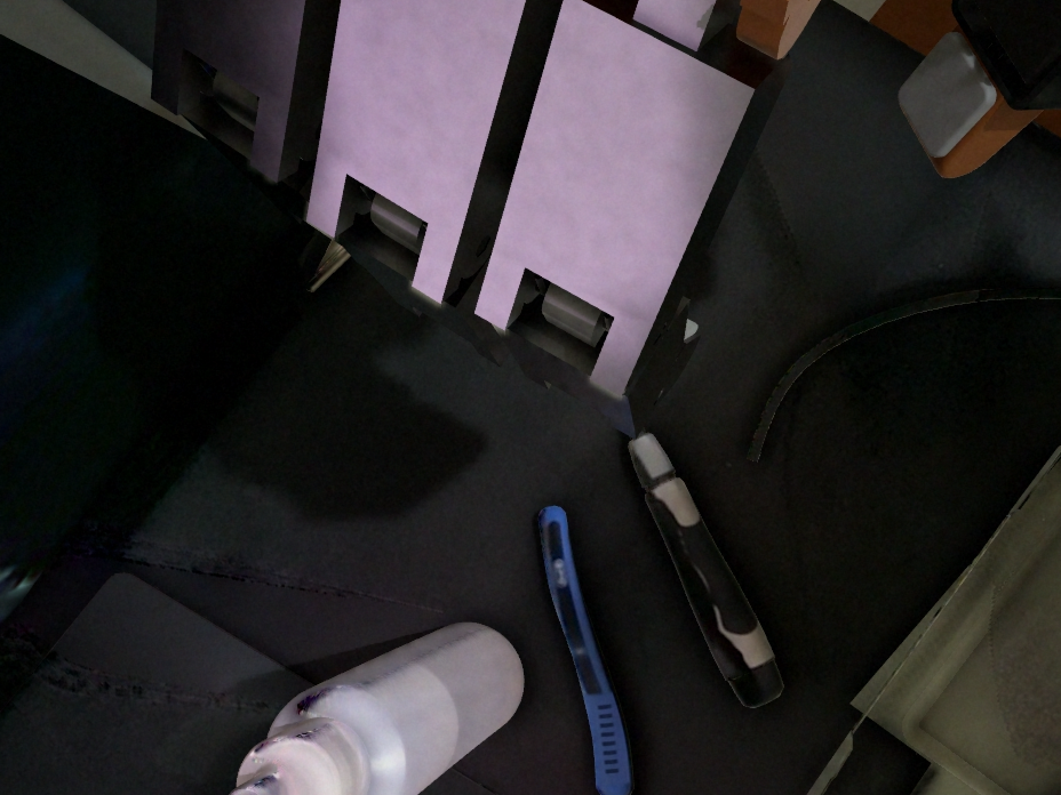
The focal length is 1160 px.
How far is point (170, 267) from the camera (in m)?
0.462
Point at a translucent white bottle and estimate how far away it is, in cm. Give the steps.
Pixel: (472, 680)
Edges: (368, 661), (443, 772)
Size in the image = √((443 - 368)² + (772 - 661)²) = 134 px
Actual size ≈ 4.6 cm
Distance from the camera = focal length × actual size / size in the image = 1160 × 4.6 / 134 = 39.8 cm
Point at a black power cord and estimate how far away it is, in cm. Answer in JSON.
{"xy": [799, 363], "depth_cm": 46.2}
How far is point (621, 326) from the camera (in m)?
0.198
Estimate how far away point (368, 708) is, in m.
0.352
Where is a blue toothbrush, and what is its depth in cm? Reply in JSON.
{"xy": [556, 555], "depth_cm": 47.3}
